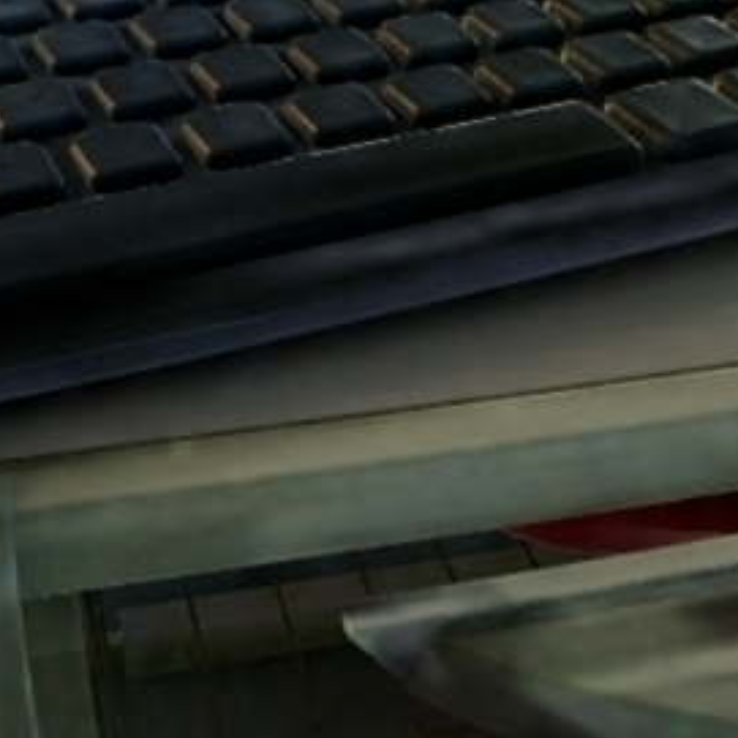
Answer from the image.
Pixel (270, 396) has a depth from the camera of 144 mm.
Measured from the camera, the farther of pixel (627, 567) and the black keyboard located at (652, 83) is the black keyboard located at (652, 83).
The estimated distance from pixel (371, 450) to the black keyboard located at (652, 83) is 101 mm.
